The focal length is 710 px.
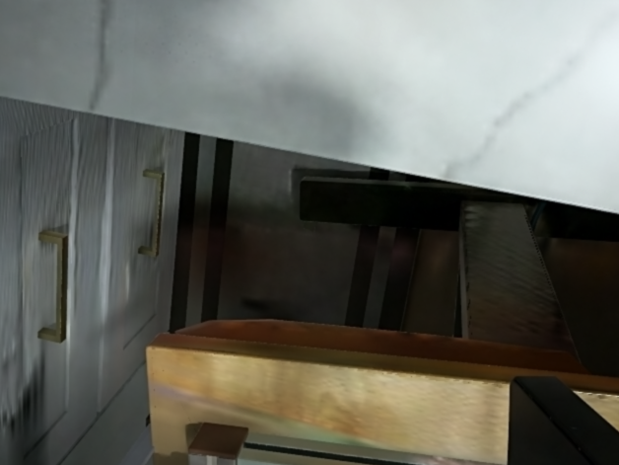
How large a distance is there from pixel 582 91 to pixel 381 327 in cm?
107.4

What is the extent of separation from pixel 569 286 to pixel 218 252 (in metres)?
0.62

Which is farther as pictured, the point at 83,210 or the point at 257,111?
the point at 83,210

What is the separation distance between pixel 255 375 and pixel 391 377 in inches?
4.15

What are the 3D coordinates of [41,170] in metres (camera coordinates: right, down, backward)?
(-0.278, -0.064, -0.736)

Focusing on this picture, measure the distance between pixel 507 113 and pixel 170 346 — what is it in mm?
376

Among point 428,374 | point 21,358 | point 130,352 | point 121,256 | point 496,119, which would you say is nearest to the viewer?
point 496,119

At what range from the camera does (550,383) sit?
112mm

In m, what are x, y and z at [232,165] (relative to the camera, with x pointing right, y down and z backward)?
(-0.137, -0.119, -1.265)

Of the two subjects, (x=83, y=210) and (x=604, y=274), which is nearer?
(x=83, y=210)

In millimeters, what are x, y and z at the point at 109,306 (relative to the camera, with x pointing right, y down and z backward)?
(-275, 102, -978)

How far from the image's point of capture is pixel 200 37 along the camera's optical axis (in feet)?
0.92

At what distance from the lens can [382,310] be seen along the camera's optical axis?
129.9 centimetres

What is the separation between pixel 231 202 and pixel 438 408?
81.4 cm

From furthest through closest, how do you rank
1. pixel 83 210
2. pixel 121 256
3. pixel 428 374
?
pixel 121 256 → pixel 83 210 → pixel 428 374

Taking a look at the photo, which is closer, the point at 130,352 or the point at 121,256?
the point at 121,256

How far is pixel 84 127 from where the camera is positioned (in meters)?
0.80

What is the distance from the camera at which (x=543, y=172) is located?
0.27 meters

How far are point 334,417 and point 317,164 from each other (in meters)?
0.73

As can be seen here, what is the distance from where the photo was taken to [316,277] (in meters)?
1.30

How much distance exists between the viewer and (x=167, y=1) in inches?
10.99

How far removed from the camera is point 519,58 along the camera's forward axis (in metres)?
0.26

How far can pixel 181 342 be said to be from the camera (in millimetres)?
574
